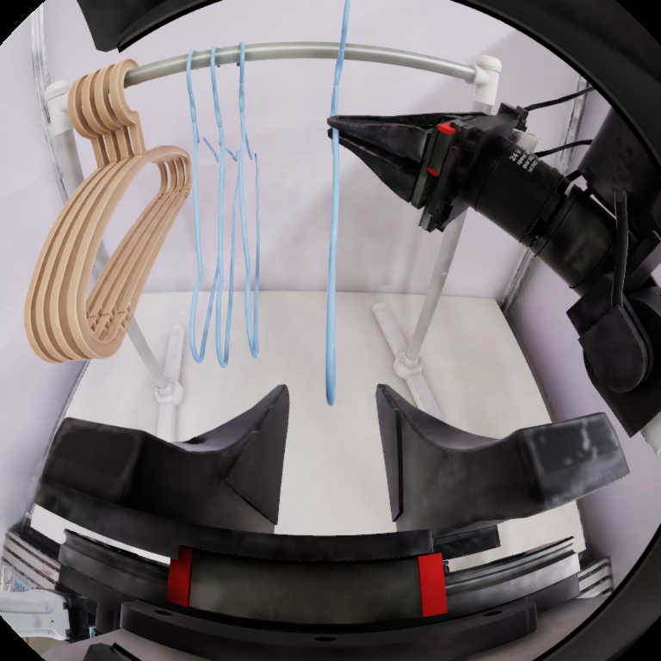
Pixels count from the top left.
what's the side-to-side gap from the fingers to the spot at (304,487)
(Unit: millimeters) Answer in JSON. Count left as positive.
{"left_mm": 43}

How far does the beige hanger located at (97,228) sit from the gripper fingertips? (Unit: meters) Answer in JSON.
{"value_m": 0.207}

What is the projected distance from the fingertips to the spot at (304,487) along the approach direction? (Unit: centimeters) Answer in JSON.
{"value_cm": 4.6}

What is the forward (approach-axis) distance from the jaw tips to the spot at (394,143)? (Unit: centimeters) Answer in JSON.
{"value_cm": 10.1}

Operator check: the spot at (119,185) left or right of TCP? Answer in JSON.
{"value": "left"}

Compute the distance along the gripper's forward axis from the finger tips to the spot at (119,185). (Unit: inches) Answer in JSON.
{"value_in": 5.9}

